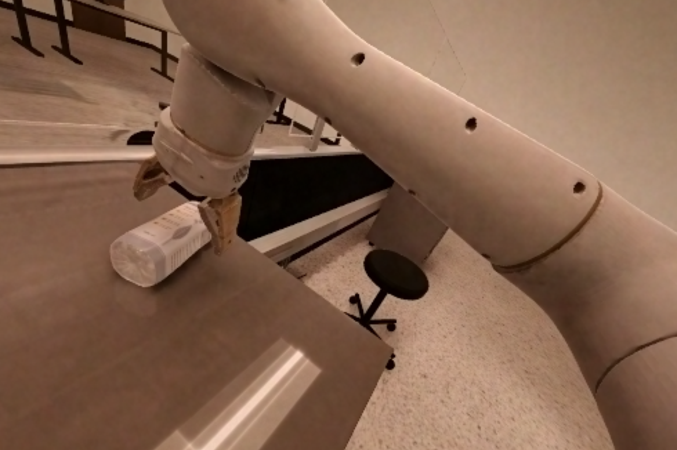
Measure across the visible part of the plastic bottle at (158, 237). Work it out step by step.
Physical span ≈ 7.0 cm
Edges: (149, 220), (175, 270)
Span in the image = √((175 − 149)² + (270 − 220)²) = 56 px
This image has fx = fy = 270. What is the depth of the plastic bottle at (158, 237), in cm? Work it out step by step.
Distance = focal length × physical span / span in the image = 270 × 7.0 / 56 = 33.8 cm
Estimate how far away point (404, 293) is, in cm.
120.6
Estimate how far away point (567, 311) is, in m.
0.196
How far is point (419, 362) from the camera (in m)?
1.609
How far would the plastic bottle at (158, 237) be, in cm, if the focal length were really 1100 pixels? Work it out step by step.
Distance = focal length × physical span / span in the image = 1100 × 7.0 / 56 = 137.5 cm
